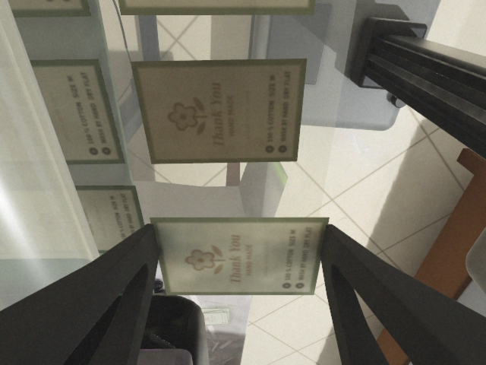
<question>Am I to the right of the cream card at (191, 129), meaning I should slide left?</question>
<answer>Yes.</answer>
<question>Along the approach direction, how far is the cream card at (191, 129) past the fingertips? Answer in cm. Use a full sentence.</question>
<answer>The forward offset of the cream card at (191, 129) from the gripper's fingertips along the tool axis is 2.8 centimetres.</answer>
